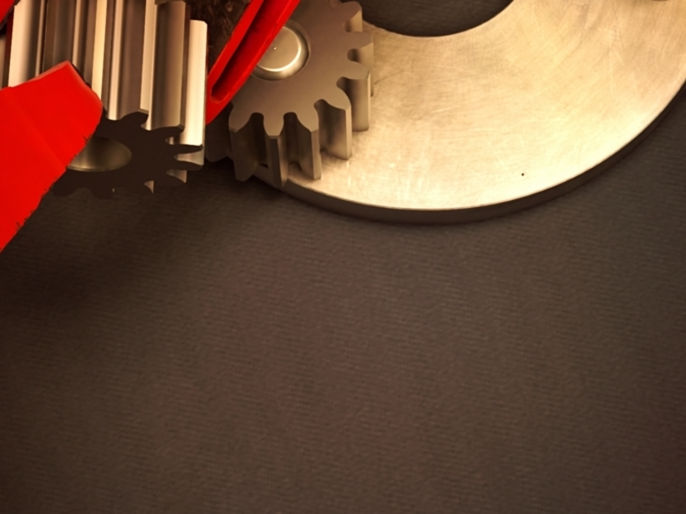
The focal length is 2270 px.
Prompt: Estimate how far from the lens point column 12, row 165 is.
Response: 35.1 centimeters

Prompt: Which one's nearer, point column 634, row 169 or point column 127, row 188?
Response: point column 127, row 188

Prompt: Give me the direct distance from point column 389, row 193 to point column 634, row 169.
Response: 5.6 centimeters

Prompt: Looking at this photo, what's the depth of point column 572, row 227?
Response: 50.5 centimeters

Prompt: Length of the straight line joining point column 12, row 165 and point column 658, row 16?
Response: 21.0 centimeters

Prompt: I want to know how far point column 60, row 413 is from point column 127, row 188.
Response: 8.0 centimeters

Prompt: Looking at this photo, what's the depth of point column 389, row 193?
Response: 50.0 centimeters

